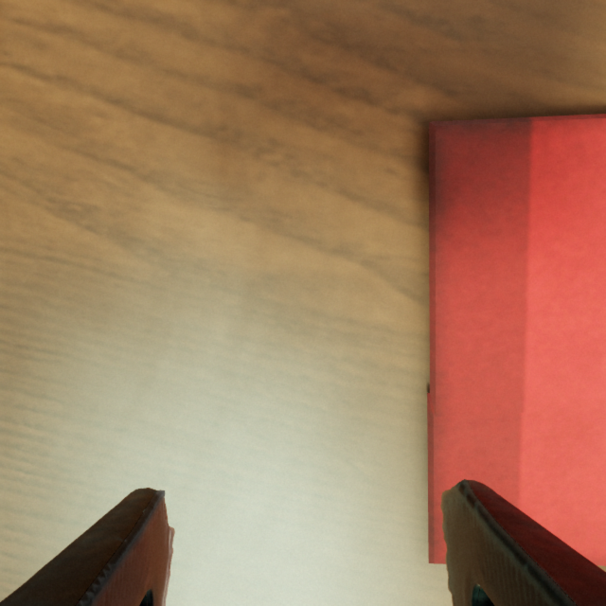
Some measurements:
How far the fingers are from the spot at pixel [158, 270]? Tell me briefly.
About 0.087 m from the spot at pixel [158, 270].

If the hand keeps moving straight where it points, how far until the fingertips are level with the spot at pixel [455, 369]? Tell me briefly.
About 0.067 m, forward only.

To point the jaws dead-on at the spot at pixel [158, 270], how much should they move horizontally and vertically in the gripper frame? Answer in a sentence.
It's 0.039 m left and 0.015 m up in the gripper's frame.

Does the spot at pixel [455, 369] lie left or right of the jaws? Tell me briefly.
Right, I think.

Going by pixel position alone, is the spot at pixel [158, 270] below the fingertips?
No.

